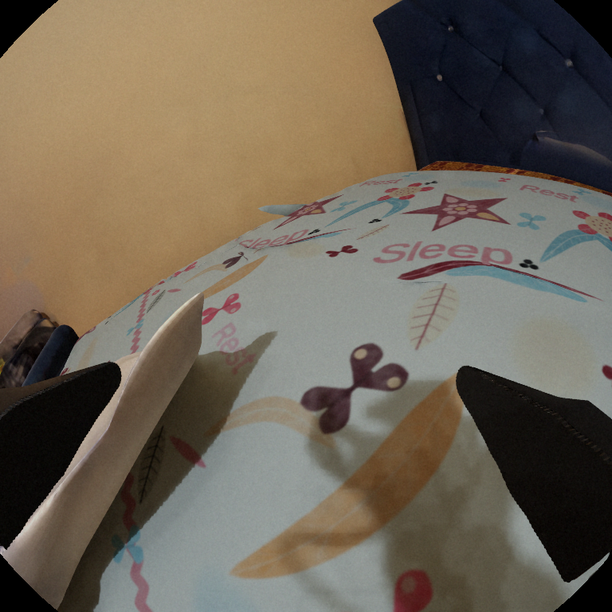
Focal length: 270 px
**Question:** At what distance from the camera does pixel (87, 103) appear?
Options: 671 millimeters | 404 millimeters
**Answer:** 671 millimeters

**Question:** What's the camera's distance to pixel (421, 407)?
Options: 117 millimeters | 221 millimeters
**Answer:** 221 millimeters

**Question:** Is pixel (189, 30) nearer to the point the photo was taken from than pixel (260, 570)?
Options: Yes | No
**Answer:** No

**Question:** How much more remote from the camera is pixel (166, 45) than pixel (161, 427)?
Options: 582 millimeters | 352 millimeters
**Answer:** 352 millimeters

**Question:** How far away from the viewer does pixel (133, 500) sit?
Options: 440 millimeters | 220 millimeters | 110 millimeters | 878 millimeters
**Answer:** 220 millimeters

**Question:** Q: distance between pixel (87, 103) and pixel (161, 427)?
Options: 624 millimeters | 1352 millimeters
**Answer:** 1352 millimeters

